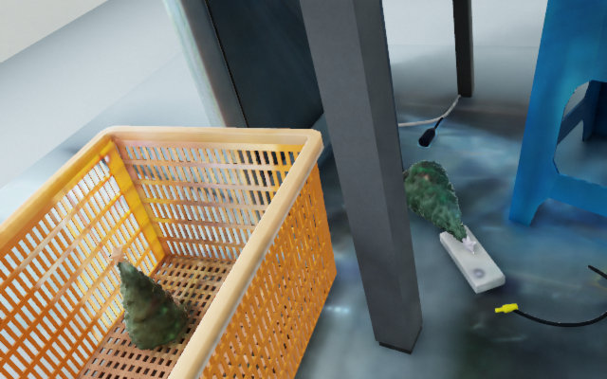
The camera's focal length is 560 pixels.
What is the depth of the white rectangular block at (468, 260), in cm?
92.8
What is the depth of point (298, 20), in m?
1.137
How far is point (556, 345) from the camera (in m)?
0.790
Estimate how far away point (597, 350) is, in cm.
77.1
